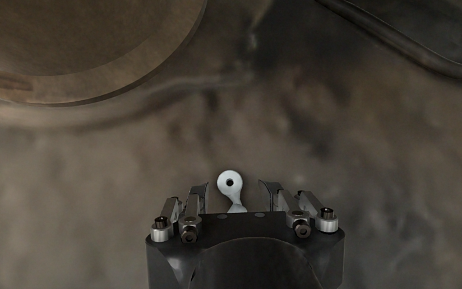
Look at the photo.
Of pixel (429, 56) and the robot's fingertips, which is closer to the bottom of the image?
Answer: The robot's fingertips are closer to the bottom edge than pixel (429, 56).
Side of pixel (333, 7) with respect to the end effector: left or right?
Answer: Pretty sure it's right.
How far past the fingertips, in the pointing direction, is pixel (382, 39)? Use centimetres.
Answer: About 6.2 centimetres along the axis.
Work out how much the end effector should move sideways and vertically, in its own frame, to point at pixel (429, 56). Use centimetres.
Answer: Move 20.9 centimetres to the right and 12.1 centimetres up.
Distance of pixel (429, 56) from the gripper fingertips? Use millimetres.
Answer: Close to 245 millimetres.
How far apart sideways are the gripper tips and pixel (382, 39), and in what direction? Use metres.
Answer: I'd say 0.166 metres to the right.
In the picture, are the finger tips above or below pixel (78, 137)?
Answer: In the picture, the finger tips are below pixel (78, 137).
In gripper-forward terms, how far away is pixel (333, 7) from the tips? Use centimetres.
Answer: 7.7 centimetres more.
